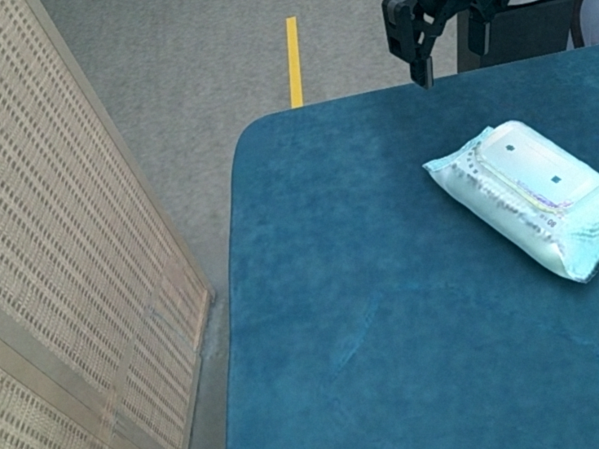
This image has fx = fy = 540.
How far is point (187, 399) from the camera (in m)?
1.288
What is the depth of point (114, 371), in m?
0.991
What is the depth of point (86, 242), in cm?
95.9
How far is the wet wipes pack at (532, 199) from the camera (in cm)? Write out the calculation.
Real size ≈ 10.2 cm
Endpoints: (505, 236), (568, 153)
Size in the image = √((568 - 505)² + (236 - 153)²) = 104 px
Depth = focal length × real size / size in the image = 540 × 10.2 / 104 = 53.0 cm
